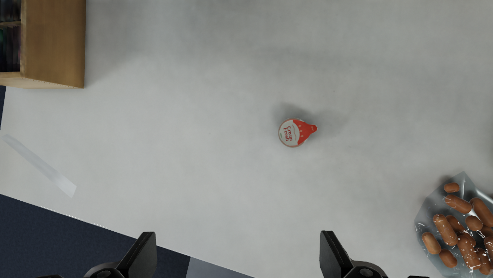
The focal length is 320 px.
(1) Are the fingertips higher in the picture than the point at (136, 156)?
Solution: No.
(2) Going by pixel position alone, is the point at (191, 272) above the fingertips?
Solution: No.
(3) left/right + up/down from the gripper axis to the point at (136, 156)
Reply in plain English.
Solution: To center the point at (136, 156) on the tool axis, the gripper moves 154 mm left and 23 mm down.
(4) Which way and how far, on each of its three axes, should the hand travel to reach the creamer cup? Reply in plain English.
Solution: Move 54 mm right, 21 mm up and 201 mm forward.
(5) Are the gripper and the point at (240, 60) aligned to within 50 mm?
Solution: no
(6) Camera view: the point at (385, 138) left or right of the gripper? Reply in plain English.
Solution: I'm going with right.
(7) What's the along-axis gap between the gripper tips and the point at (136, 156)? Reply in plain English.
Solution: Around 285 mm to go.
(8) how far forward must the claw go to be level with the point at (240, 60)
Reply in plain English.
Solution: Roughly 264 mm ahead of the tips.
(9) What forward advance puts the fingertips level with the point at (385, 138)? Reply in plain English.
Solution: 199 mm from the fingertips.
